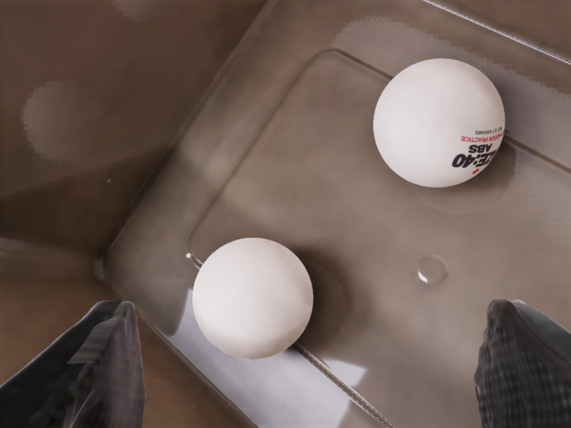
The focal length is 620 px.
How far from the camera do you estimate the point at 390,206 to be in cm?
21.5

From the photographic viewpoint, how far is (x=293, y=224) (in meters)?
0.23

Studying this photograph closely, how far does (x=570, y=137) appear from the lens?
7.78 inches

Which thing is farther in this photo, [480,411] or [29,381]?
[480,411]

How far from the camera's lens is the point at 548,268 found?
0.624 feet

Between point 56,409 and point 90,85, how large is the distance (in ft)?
0.58

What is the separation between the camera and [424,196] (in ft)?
0.69

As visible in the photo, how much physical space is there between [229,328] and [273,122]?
0.294 ft

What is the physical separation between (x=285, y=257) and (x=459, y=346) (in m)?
0.06

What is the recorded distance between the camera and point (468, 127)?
0.18 m

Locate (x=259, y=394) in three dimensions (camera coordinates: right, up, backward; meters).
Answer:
(-0.009, -0.064, -0.220)

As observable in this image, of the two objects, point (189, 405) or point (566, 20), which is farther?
point (189, 405)

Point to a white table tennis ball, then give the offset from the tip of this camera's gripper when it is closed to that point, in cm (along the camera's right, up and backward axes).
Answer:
[229,291], offset (-2.2, -0.2, -8.7)

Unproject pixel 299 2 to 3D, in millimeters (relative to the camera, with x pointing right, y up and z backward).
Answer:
(6, 86, -253)

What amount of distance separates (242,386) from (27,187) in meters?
0.11

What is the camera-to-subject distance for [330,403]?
8.23 inches

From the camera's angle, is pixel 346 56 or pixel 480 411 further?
pixel 346 56

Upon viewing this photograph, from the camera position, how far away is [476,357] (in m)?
0.19
